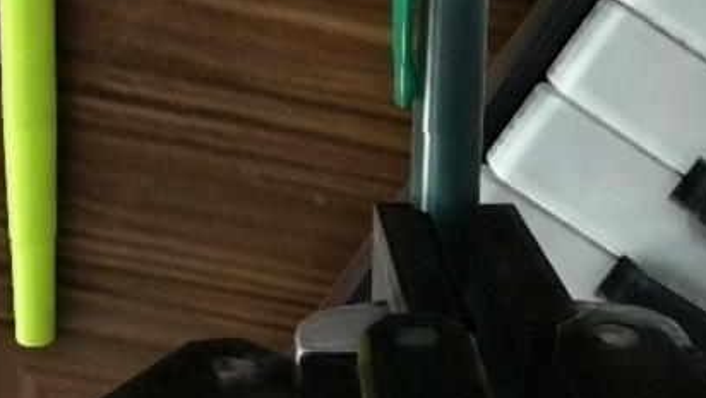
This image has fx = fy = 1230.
**Question:** What is the depth value of the lime highlighter at <17, 23>?
**Answer:** roughly 23.9cm

**Question:** The lime highlighter at <17, 23> and the point at <146, 38>: distance?
**Answer:** roughly 2.8cm

**Question:** please estimate depth for the ballpoint pen at <449, 67>
**Answer:** roughly 15.7cm

**Question:** Please tell me the depth of the point at <535, 55> as seen from the camera.
**Answer:** roughly 22.8cm

**Question:** Give me the direct distance from the ballpoint pen at <449, 67> to the point at <535, 55>.
**Answer:** roughly 7.4cm

